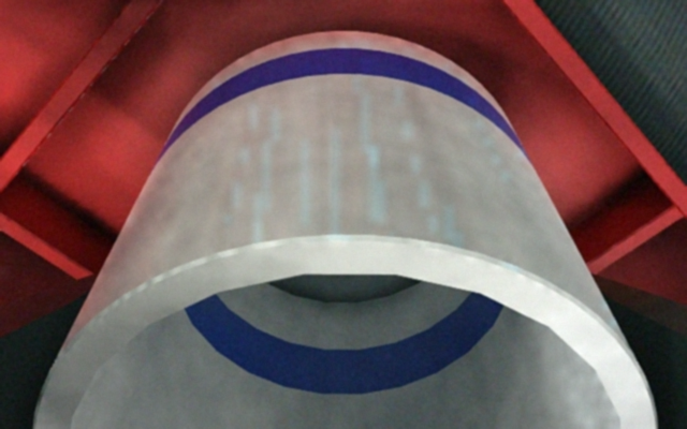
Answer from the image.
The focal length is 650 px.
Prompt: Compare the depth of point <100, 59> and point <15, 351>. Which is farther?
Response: Of point <100, 59> and point <15, 351>, the more remote from the camera is point <100, 59>.

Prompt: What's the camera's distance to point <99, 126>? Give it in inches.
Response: Point <99, 126> is at a depth of 4.1 in.

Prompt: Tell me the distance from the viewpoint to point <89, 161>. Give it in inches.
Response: The camera sees point <89, 161> at a depth of 4.2 in.

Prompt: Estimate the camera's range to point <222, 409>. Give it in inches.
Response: Point <222, 409> lies at roughly 3.5 in from the camera.

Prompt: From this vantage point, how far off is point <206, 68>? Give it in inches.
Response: In this image, the depth of point <206, 68> is roughly 3.9 in.

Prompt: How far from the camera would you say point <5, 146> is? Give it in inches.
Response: The camera sees point <5, 146> at a depth of 4.2 in.

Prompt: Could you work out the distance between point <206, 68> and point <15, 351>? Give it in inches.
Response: The Euclidean distance from point <206, 68> to point <15, 351> measures 2.1 in.

